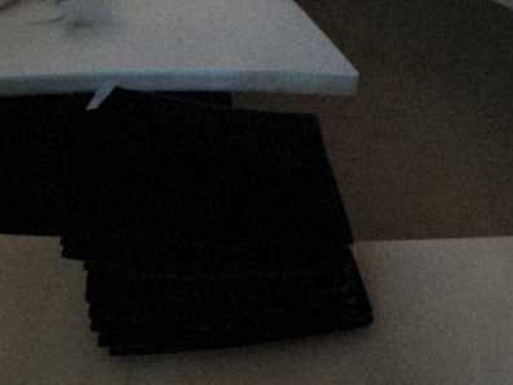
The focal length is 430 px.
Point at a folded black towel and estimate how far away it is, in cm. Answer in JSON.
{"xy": [193, 152], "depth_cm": 24.7}
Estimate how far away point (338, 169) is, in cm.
170.0
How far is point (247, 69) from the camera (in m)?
0.579
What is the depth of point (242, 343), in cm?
25.3
